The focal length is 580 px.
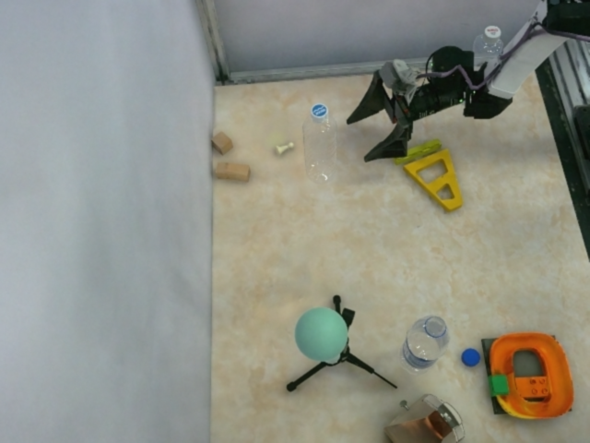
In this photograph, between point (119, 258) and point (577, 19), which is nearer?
point (119, 258)

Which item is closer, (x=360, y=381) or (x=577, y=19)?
(x=577, y=19)

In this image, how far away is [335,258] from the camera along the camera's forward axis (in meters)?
1.103

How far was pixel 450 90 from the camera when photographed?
102.2cm

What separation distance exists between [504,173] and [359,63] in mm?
422

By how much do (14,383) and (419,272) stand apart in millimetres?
825

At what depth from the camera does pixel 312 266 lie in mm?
1099

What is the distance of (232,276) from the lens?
109.9 centimetres

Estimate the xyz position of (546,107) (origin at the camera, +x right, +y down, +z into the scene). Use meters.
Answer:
(0.538, -0.244, 1.236)

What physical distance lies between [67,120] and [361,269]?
0.710 meters

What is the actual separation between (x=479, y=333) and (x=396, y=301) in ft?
0.508

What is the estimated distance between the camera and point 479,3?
1208 millimetres

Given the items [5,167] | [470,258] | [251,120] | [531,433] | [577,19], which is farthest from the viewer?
[251,120]

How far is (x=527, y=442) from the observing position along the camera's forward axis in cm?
94.7

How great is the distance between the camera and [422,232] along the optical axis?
1116 millimetres

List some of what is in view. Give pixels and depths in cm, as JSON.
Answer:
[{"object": "green rod", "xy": [330, 328], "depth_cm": 49.6}, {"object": "long wooden block", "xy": [222, 169], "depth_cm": 116.9}, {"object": "clear bottle", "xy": [316, 172], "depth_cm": 112.2}]

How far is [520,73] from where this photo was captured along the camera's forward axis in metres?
0.962

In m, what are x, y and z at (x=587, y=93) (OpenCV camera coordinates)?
(0.625, -0.272, 1.232)
